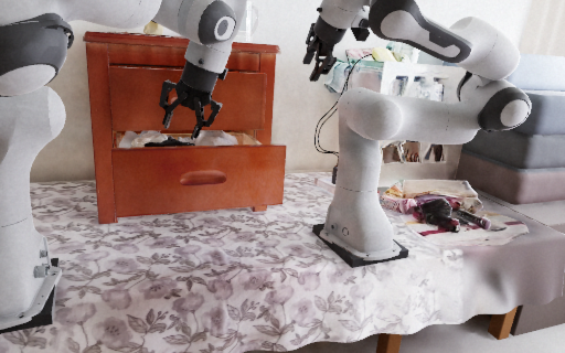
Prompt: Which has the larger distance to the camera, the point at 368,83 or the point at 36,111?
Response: The point at 368,83

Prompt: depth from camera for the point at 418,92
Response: 58.1 inches

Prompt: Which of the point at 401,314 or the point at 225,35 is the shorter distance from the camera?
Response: The point at 225,35

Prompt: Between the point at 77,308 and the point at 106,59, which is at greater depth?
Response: The point at 106,59

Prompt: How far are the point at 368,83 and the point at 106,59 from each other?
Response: 34.8 inches

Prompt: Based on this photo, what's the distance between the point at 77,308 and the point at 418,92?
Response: 49.4 inches

